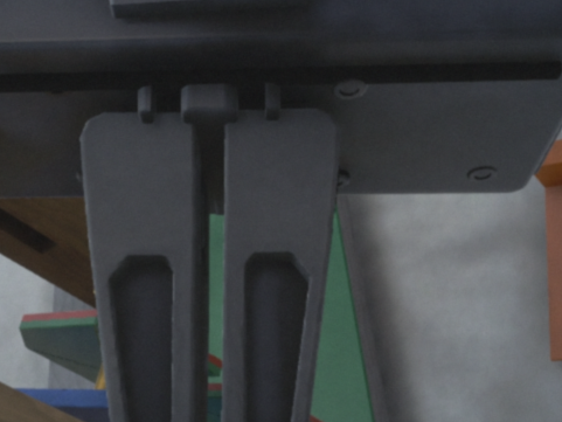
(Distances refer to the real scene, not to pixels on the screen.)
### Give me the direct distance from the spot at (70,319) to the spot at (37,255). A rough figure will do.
9 in

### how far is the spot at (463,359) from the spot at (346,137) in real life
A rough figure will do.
9 in

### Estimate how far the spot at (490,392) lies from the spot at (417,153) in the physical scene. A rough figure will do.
9 in

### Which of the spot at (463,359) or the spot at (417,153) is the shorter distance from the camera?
the spot at (417,153)

